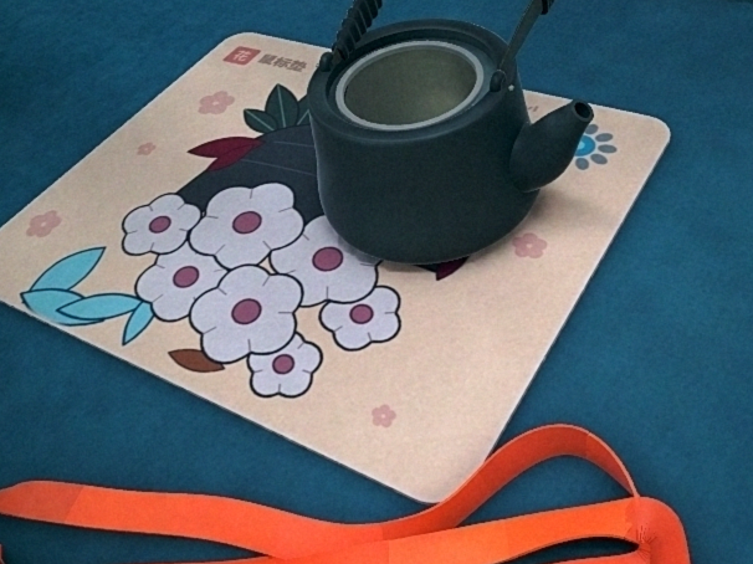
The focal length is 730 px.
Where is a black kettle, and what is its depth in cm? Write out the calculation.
Pixel: (418, 206)
Opposite edges: (309, 119), (592, 119)
Apparent span = 592 - 309 = 283 px
Physical span ≈ 10.1 cm
Distance = focal length * physical span / apparent span = 730 * 10.1 / 283 = 26.1 cm
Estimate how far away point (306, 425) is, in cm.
25.4
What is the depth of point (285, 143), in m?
0.35
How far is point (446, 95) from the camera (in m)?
0.31
